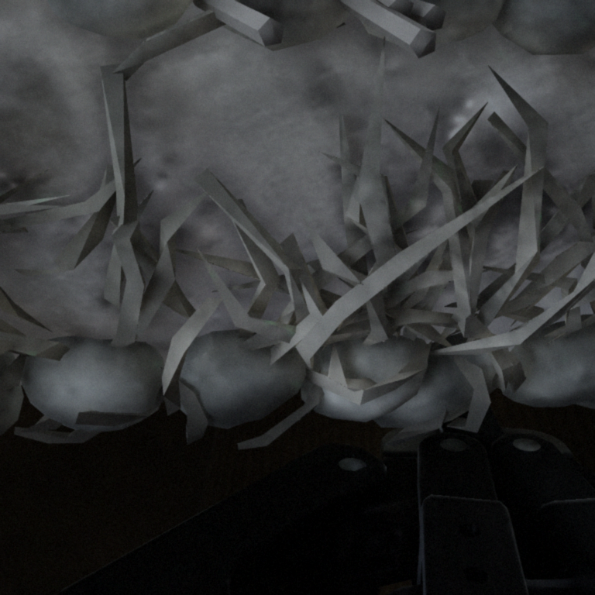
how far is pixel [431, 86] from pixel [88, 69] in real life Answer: The 3D distance between pixel [88, 69] and pixel [431, 86] comes to 3.8 cm.
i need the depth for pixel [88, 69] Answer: As far as I can tell, pixel [88, 69] is 7.2 cm from the camera.
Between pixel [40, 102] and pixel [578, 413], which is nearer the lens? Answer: In this photo, of pixel [578, 413] and pixel [40, 102], the one closer to the camera is pixel [40, 102].
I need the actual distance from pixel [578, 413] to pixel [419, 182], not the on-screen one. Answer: The actual distance between pixel [578, 413] and pixel [419, 182] is close to 14.6 cm.
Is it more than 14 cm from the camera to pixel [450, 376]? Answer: no
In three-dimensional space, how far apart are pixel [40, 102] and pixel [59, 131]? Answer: A string stretched from pixel [40, 102] to pixel [59, 131] would measure 0.3 cm.
